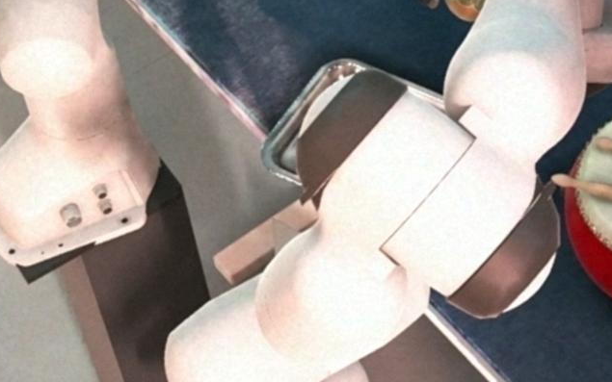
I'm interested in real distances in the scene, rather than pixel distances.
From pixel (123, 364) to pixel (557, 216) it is 1.11 m.
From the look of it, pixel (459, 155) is 1.53 m from the camera.
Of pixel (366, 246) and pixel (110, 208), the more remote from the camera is pixel (110, 208).
